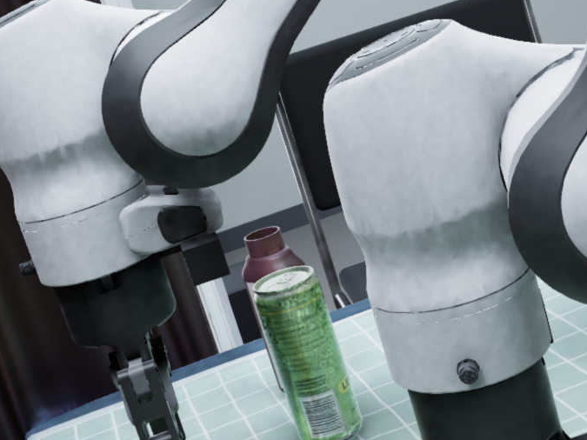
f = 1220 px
point (x=498, y=130) camera distance - 60.4 cm.
depth of point (x=136, y=274) - 79.9 cm.
point (x=219, y=373)-the green drink can located at (x=297, y=299) closer to camera - The green drink can located at (x=297, y=299).
farther of point (x=76, y=89) and point (x=209, y=387) - Point (x=209, y=387).
distance from the green drink can located at (x=297, y=299) to point (x=498, y=130) - 41.6 cm.
